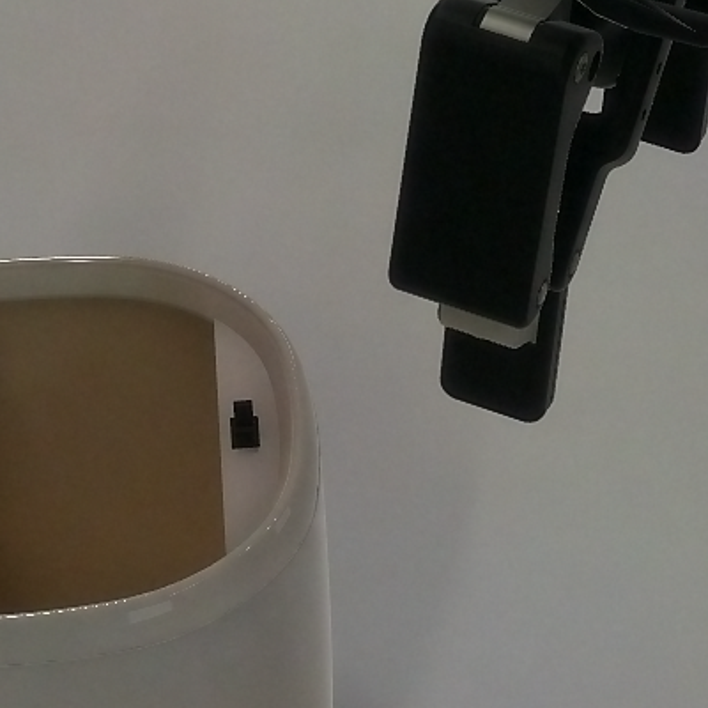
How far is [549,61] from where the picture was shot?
639mm

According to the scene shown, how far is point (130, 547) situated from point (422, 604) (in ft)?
0.284

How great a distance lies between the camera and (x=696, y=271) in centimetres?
110.9

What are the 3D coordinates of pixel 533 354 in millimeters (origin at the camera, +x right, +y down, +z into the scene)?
(34, 0, 709)

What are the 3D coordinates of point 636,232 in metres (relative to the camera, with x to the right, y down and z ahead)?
(0.085, -0.037, 1.124)

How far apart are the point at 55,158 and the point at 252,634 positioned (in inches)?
14.11

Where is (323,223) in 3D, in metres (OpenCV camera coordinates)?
(-0.009, -0.040, 1.134)

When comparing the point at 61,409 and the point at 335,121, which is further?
the point at 335,121

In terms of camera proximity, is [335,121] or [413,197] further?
[335,121]

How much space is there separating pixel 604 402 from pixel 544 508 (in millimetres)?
47

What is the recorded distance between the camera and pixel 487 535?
3.372 ft

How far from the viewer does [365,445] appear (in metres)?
1.058

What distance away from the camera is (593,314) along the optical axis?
1.097m

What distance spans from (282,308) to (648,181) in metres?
0.124

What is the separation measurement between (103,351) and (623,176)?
0.266 meters

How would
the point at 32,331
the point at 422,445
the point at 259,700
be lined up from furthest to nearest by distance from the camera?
the point at 422,445 → the point at 32,331 → the point at 259,700

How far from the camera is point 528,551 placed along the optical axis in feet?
3.354

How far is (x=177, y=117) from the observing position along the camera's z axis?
1178mm

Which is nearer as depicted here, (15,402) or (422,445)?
(15,402)

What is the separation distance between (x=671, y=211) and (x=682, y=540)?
0.144 m

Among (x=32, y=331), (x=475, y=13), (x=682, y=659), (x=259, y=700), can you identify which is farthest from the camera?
(x=682, y=659)

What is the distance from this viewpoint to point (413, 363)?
3.555 ft

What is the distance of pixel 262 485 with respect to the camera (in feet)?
2.796
